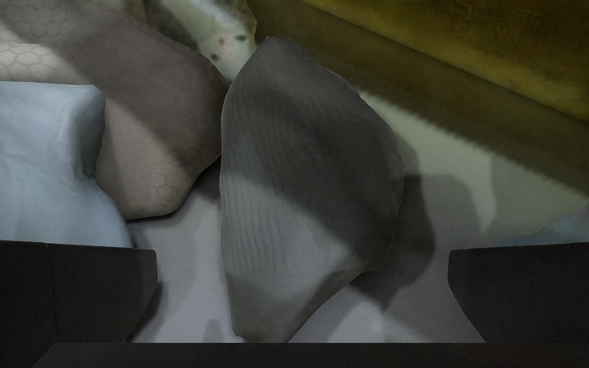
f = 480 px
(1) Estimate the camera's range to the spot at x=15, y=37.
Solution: Approx. 188 millimeters
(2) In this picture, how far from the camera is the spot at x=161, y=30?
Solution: Approx. 237 millimeters
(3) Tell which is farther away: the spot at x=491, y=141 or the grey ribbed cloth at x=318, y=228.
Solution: The spot at x=491, y=141
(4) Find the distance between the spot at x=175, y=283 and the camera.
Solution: Approx. 197 millimeters
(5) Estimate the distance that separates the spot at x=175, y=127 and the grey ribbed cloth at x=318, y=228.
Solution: Approx. 74 millimeters
